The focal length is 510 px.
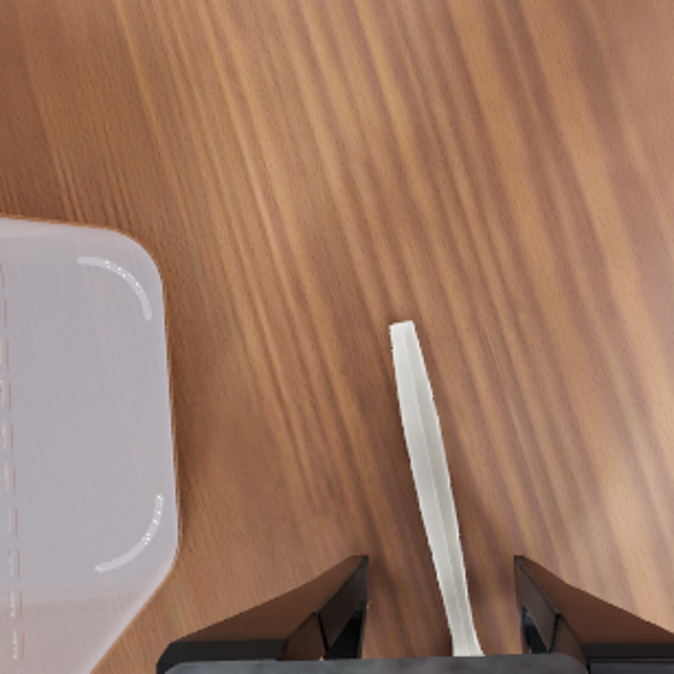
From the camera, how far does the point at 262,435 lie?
0.18 meters

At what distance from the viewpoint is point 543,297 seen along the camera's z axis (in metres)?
0.15

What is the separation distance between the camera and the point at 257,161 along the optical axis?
0.558 ft

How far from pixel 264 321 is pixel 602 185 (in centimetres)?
11.9

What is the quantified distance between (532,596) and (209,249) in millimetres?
137

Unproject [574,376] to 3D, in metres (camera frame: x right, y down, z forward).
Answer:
(0.078, 0.011, 0.157)

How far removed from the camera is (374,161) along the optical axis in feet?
0.53

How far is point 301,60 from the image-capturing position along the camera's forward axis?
0.16 meters

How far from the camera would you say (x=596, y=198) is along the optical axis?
0.477 ft

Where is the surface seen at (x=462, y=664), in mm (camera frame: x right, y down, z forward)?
(22, 50, 92)

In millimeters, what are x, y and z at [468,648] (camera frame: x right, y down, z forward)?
(45, 93, 177)

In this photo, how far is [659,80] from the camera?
0.13 metres

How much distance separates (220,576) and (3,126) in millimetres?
163

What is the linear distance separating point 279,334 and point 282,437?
1.30 inches

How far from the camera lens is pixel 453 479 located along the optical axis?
172 millimetres

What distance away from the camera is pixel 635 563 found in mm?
162
